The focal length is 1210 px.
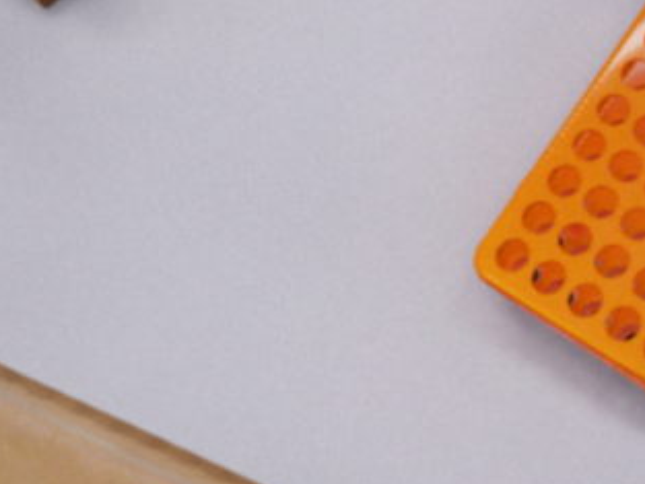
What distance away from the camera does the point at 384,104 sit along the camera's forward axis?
69.9cm

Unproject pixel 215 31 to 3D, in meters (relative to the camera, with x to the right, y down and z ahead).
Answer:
(-0.065, -0.128, 0.748)

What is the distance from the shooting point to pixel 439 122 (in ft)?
2.246

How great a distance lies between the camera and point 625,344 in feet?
1.880

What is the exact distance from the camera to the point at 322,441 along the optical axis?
65.9cm

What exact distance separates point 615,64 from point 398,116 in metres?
0.135

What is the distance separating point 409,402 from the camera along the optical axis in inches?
25.55

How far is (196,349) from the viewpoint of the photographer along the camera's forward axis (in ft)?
2.288

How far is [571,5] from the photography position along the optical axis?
2.220 ft

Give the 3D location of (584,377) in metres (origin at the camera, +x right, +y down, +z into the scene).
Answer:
(0.136, 0.071, 0.622)

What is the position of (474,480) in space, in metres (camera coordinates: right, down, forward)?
(0.080, 0.125, 0.627)

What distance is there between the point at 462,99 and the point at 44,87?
10.63 inches

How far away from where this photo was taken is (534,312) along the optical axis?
593mm

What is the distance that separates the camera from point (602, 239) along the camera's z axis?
23.24 inches
